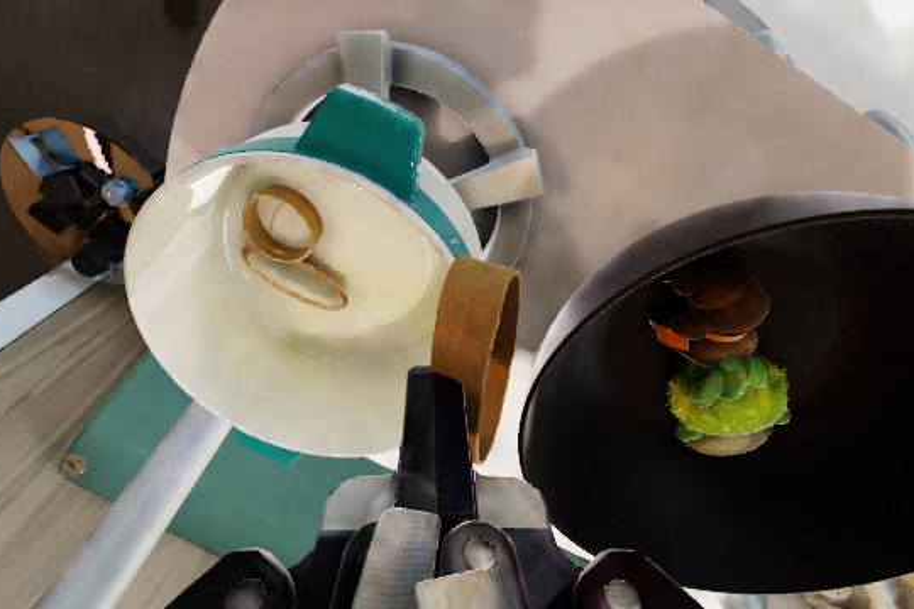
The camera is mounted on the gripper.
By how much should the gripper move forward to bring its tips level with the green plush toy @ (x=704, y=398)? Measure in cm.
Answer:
5.3 cm.
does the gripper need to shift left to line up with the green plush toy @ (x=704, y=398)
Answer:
No.
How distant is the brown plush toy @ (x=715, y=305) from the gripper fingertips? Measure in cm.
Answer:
11.9 cm.
